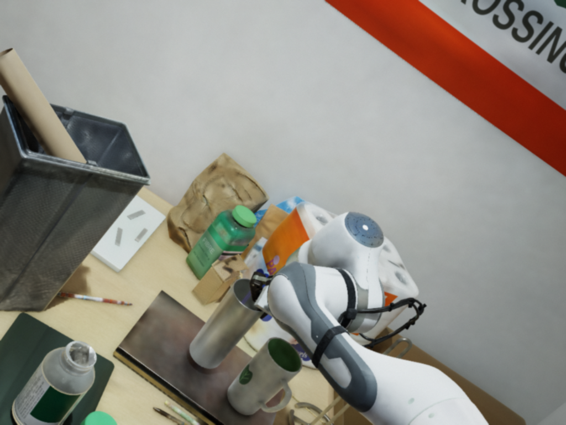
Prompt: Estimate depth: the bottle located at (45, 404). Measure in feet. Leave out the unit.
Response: 3.1

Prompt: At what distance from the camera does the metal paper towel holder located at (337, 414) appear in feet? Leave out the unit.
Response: 4.6

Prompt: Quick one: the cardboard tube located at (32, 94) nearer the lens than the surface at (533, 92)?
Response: yes

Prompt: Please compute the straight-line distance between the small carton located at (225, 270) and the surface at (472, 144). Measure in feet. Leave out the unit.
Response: 2.3

